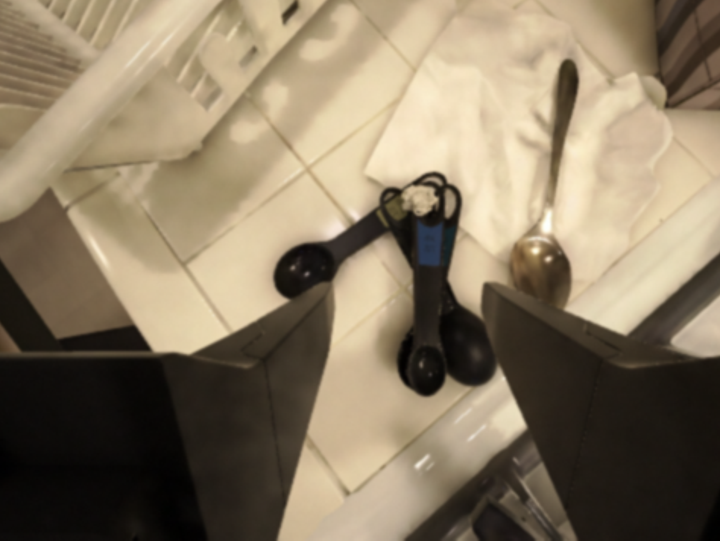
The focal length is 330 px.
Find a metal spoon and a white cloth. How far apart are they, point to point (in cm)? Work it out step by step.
Metal spoon: pixel (543, 256), depth ≈ 22.8 cm
White cloth: pixel (483, 79), depth ≈ 24.4 cm
Difference in the image plane ≈ 13.3 cm
Depth difference = 24.4 − 22.8 = 1.6 cm
Distance = √(difference in the image plane² + depth difference²) = √(13.3² + 1.6²) = 13.4 cm
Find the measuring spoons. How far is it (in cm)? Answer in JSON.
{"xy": [441, 347], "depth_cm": 20.8}
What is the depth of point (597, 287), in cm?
23.5
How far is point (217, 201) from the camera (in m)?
0.24
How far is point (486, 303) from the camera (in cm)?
10.3
